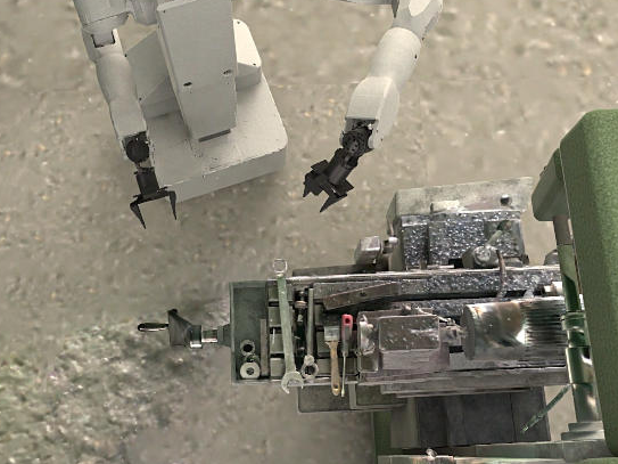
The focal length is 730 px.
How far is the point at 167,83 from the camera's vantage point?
2.532 meters

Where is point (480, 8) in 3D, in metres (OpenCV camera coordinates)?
(0.737, -0.957, 3.143)

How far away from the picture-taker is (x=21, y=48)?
299.3 centimetres

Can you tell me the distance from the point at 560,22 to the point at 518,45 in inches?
8.79

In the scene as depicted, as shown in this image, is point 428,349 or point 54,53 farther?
point 54,53

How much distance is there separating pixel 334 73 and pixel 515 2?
86.2 cm

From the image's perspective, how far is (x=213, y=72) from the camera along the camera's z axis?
207.0 centimetres

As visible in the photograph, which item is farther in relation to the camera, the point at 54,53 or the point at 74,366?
the point at 54,53

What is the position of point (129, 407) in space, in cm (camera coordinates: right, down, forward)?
(-64.5, 62.8, 259.9)

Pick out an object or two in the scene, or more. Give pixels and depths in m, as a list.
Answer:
- large wrench (283, 296): 1.703 m
- wooden handled paint brush (334, 323): 1.691 m
- metal bar (376, 292): 1.709 m
- long ring spanner (307, 361): 1.663 m
- red handled screwdriver (344, 343): 1.669 m

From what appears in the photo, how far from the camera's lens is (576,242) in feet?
3.807

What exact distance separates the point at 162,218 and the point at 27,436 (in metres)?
0.917

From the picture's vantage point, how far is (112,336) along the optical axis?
2.669 meters

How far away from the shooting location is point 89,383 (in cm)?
261.7

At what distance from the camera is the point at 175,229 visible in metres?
2.798

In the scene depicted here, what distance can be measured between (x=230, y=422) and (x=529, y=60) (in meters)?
1.910

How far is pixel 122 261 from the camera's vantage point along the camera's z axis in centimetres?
275.2
